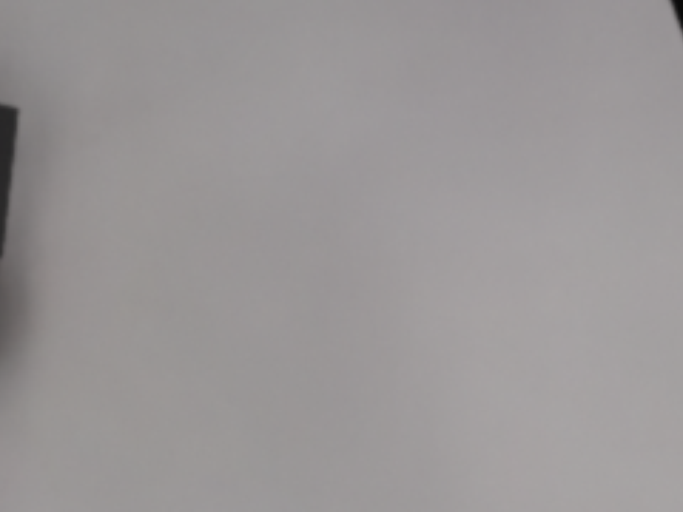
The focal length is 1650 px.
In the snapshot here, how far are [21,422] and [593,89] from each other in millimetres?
114

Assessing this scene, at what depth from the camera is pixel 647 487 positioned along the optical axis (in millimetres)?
296

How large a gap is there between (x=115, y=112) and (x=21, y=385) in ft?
0.165

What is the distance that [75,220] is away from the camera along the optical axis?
0.282m

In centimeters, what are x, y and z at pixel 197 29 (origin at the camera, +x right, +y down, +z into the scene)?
(-2.4, -3.9, 28.1)

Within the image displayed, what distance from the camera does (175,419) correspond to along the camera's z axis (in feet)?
0.940

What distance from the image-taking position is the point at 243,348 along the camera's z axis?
0.287 m

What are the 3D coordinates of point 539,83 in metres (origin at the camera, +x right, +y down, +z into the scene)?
(0.033, -0.029, 0.288)

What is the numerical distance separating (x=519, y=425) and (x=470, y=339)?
0.017 metres

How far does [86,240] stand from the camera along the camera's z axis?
282mm

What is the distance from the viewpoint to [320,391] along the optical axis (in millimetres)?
289

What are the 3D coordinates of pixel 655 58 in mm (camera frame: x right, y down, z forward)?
(53, -34, 289)

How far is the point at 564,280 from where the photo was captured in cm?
29.1

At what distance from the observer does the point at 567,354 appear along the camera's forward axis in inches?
11.51

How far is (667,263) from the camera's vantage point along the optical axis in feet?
0.960
